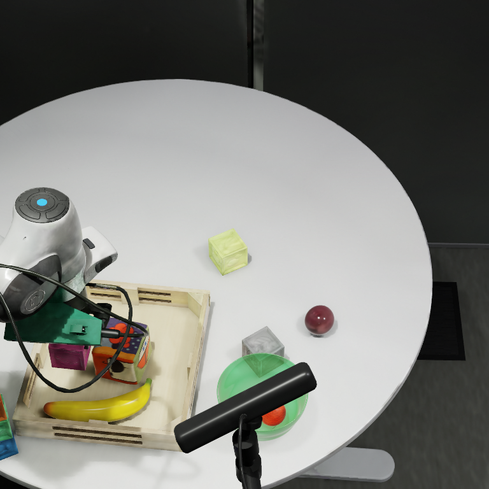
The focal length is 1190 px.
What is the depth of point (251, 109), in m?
2.505
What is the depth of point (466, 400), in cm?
294.9
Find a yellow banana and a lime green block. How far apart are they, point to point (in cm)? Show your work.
Yellow banana: at (71, 409), depth: about 197.7 cm
Lime green block: at (233, 256), depth: about 220.2 cm
Gap across the image: about 35.5 cm
Depth gap = 220.2 - 197.7 = 22.5 cm
Straight-line distance = sqrt(gap across the image^2 + depth gap^2) = sqrt(35.5^2 + 22.5^2) = 42.0 cm
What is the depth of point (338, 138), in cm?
246.3
